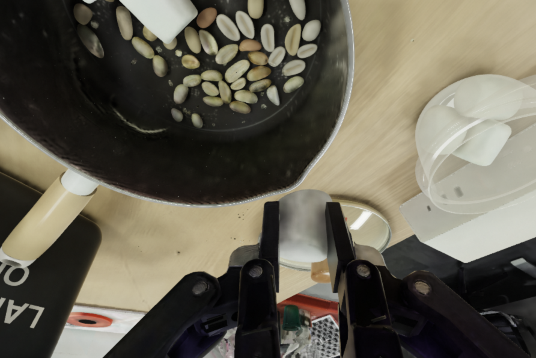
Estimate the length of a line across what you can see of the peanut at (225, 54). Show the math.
Real size ~ 1.7 cm
Opposite edges: (217, 63), (236, 44)
Size in pixels = sqrt((236 - 217)**2 + (63 - 44)**2) = 27 px
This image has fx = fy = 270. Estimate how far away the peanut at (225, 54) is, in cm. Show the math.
Depth = focal length * real size / size in pixels = 270 * 1.7 / 27 = 17.0 cm
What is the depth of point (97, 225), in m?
0.33
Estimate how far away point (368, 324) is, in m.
0.07
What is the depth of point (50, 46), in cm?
15.1
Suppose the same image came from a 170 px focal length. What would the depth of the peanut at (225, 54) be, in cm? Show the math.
Depth = focal length * real size / size in pixels = 170 * 1.7 / 27 = 10.7 cm
